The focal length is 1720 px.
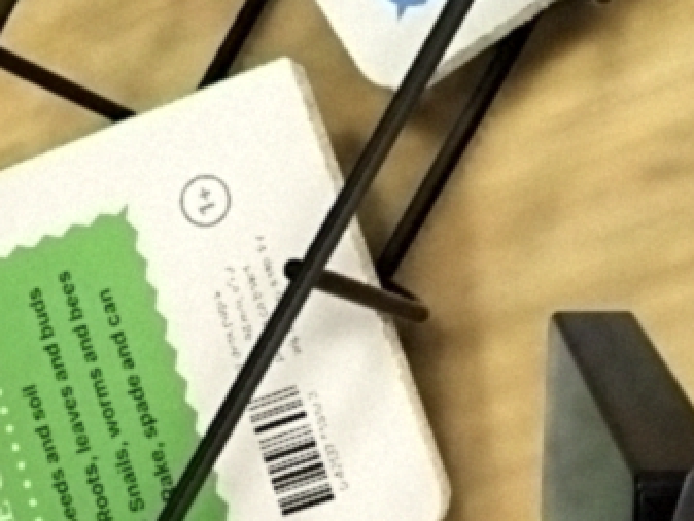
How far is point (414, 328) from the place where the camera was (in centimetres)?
32.5

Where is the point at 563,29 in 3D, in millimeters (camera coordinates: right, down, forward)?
(40, -43, 321)

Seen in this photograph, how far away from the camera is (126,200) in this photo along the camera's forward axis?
0.315m

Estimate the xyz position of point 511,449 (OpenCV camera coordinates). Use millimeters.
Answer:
(29, 34, 309)

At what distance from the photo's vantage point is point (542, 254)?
314 millimetres

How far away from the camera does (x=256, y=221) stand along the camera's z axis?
31.0 cm

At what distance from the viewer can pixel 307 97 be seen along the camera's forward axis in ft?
1.030

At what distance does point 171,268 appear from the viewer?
313mm

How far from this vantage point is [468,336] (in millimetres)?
318

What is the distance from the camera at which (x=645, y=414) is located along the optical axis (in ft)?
0.416

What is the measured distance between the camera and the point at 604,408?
0.128 m
